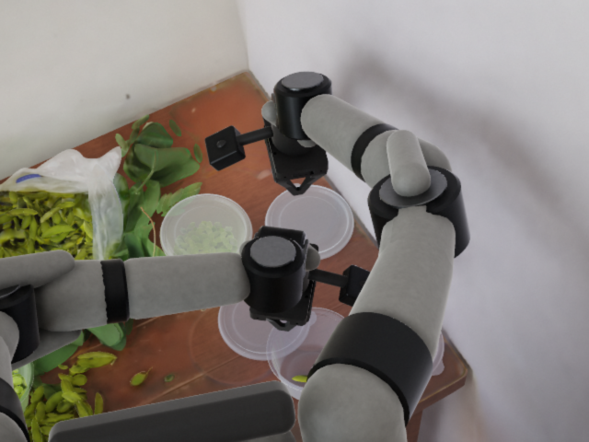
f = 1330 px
**Question:** Quick one: depth of the translucent plastic bag near <83, 178>? (in feet) Digits only.
**Answer:** 5.7

**Question:** Taking 10 feet as the threshold, is the spot at pixel <59, 219> beyond it from the camera? Reply YES or NO.
**Answer:** NO

**Question:** Estimate how far from the lens the spot at pixel <129, 255> is. (in feet) Digits only.
**Answer:** 5.6

**Question:** Give an estimate of the distance between the spot at pixel <59, 219> and the translucent plastic bag near <83, 178>. (in feet) Digits only.
**Answer:** 0.2

